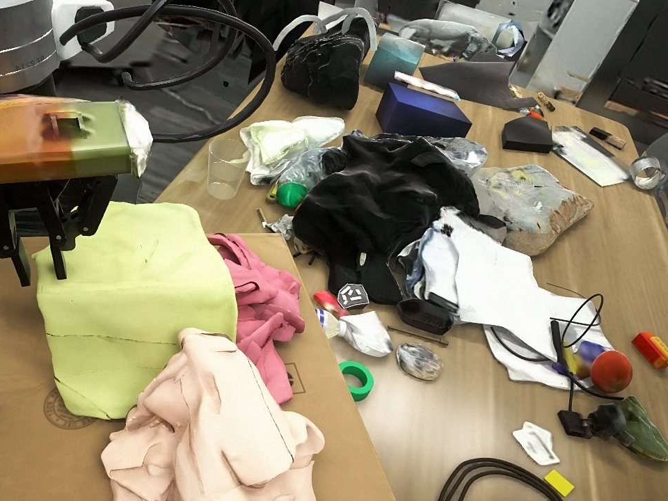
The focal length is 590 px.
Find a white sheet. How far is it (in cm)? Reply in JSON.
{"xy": [500, 303], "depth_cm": 115.5}
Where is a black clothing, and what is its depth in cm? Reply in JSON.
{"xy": [383, 192], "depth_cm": 124.9}
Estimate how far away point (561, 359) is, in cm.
112.0
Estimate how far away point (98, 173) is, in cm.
32.9
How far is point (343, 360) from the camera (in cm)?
100.8
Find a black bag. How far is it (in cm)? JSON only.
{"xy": [321, 60], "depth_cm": 159.3}
